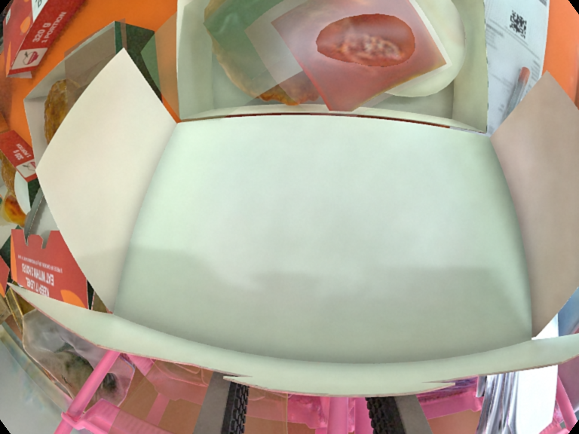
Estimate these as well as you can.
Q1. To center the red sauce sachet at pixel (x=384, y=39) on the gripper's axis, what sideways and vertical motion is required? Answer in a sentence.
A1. The sideways and vertical offset from the gripper's axis to the red sauce sachet at pixel (x=384, y=39) is 4.1 cm to the right and 12.8 cm up.

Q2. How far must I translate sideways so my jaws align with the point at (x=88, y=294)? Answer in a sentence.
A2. I need to move sideways to line up with the point at (x=88, y=294), and the move is 12.2 cm to the left.

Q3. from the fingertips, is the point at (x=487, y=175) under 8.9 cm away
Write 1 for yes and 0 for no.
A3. 0

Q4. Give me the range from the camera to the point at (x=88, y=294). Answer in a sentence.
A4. Seen from the camera, the point at (x=88, y=294) lies at a depth of 10.1 cm.

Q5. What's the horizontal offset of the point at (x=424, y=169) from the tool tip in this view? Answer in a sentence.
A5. Laterally, the point at (x=424, y=169) lies away from the gripper tips by 5.2 cm to the right.

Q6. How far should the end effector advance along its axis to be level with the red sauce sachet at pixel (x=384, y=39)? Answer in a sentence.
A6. The along-axis distance from the fingertips to the red sauce sachet at pixel (x=384, y=39) works out to 5.1 cm.

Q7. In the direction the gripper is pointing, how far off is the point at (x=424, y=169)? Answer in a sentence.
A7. Depth-wise, along the approach, the point at (x=424, y=169) lies in front of the fingers by 2.8 cm.

